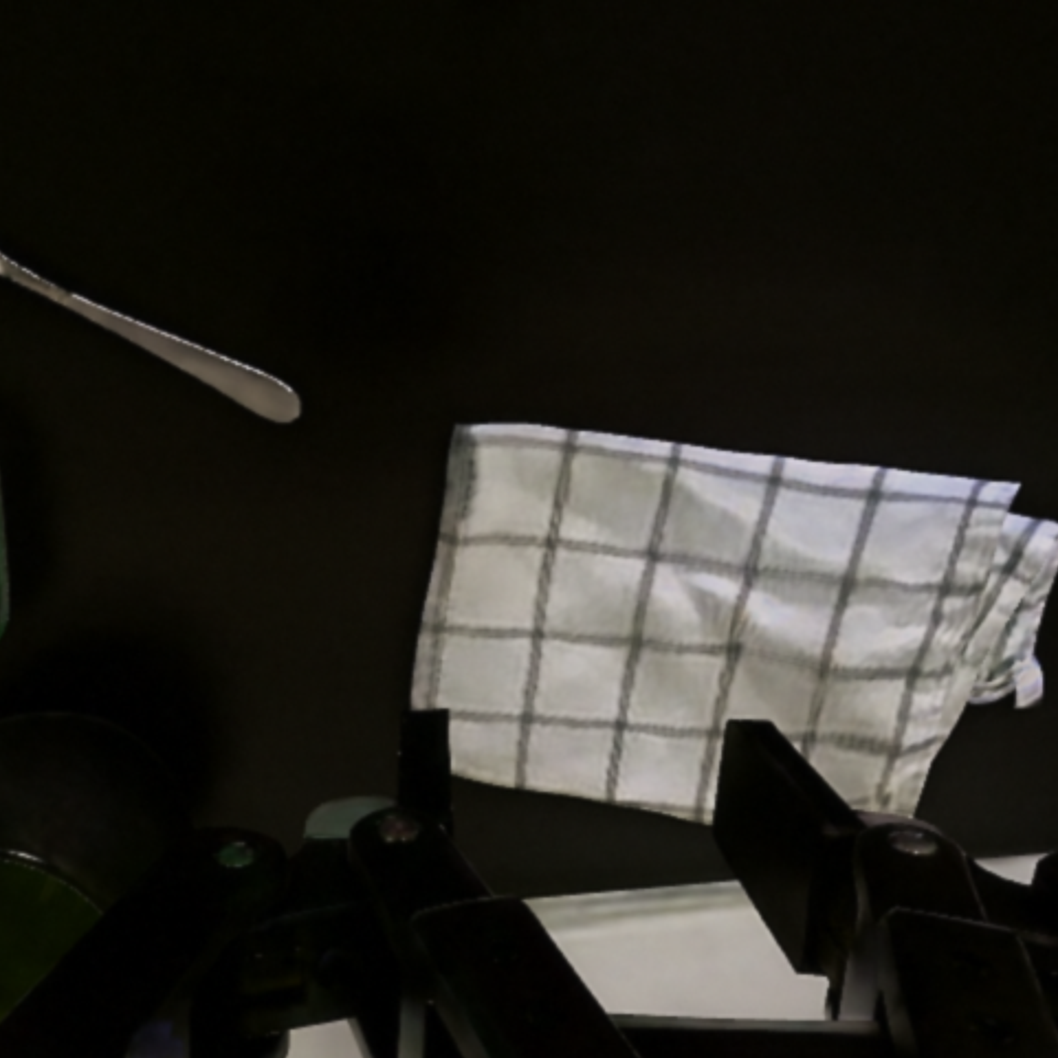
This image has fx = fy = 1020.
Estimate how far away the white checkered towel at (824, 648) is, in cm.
40.8
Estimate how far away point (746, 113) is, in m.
0.337
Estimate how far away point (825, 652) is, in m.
0.396
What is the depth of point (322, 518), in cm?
37.7
